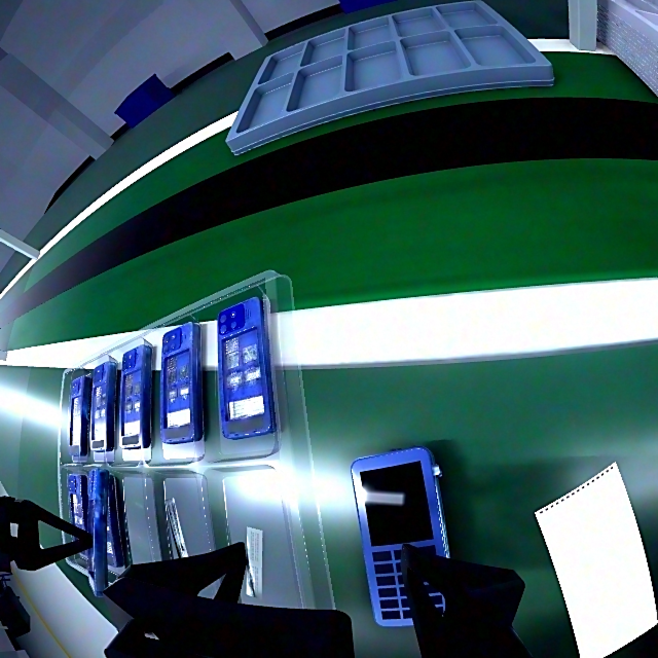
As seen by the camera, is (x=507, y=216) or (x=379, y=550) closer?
(x=379, y=550)

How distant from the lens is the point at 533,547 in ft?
0.51

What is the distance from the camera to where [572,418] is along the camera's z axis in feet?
0.58

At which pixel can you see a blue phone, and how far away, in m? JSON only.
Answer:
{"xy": [100, 524], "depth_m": 0.204}

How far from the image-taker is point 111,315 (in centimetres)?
45.5

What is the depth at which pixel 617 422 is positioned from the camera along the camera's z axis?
0.16m

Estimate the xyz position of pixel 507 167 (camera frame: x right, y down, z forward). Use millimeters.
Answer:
(174, -158, 258)

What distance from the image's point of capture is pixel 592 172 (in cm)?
21.8

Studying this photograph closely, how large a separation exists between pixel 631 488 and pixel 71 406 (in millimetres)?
695

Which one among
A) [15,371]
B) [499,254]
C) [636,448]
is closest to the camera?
[636,448]

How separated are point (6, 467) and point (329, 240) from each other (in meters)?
1.14

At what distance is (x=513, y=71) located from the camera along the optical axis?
10.42 inches

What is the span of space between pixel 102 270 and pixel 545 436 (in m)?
0.72

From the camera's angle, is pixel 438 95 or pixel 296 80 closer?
pixel 438 95

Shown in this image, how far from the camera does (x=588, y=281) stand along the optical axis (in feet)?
0.65

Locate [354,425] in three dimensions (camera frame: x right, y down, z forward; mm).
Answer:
(19, 74, 242)

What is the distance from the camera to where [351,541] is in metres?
0.21

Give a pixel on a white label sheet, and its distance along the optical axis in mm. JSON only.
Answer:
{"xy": [595, 578], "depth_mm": 123}

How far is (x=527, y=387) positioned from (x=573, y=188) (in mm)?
194
